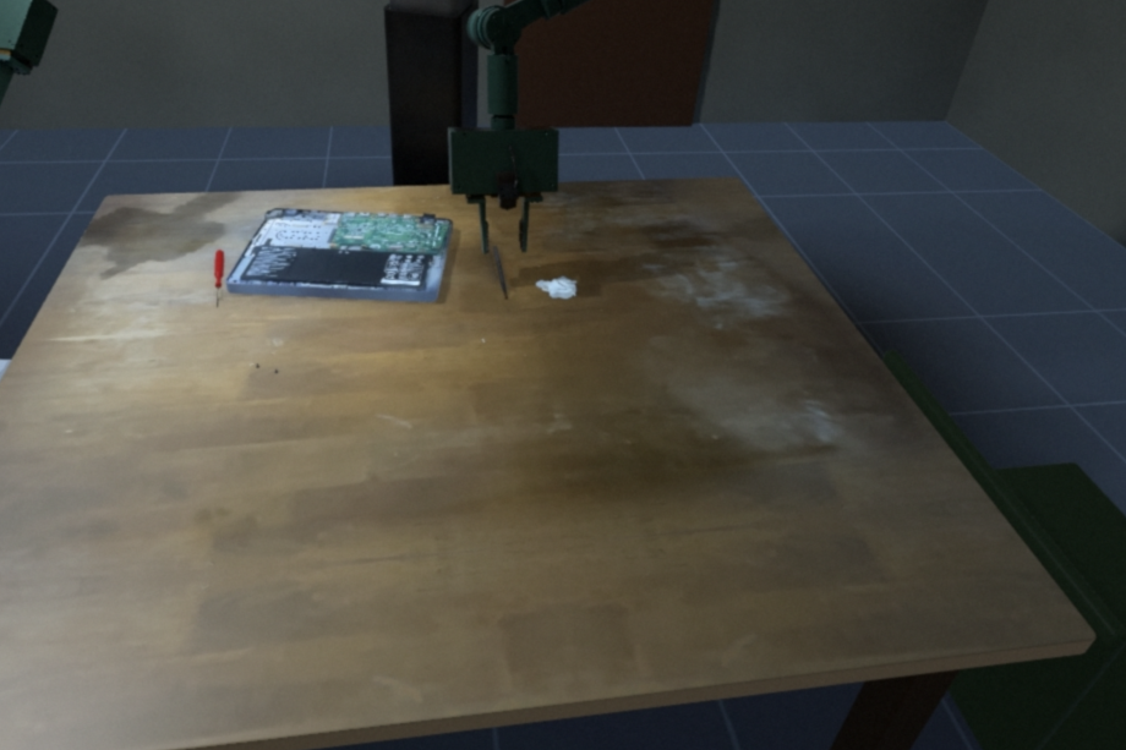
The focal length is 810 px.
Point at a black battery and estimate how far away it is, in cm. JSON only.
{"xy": [269, 259], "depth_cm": 118.5}
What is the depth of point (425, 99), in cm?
146.5
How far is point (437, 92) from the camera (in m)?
1.452
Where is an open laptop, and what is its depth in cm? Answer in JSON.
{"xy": [294, 230], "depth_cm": 126.9}
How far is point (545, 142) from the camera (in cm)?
112.3
